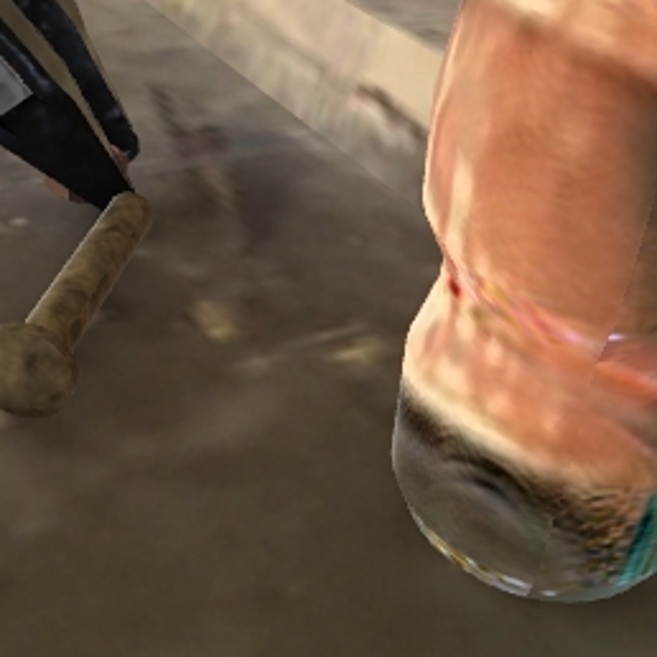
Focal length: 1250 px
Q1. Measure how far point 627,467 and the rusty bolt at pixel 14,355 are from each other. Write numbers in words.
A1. Ninety-six millimetres.

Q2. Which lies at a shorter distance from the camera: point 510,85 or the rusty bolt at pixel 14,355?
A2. Point 510,85.

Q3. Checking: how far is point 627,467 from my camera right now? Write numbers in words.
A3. One hundred seventy-three millimetres.

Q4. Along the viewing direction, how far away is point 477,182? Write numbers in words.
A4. One hundred fifty-eight millimetres.

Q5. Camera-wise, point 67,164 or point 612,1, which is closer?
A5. Point 612,1.

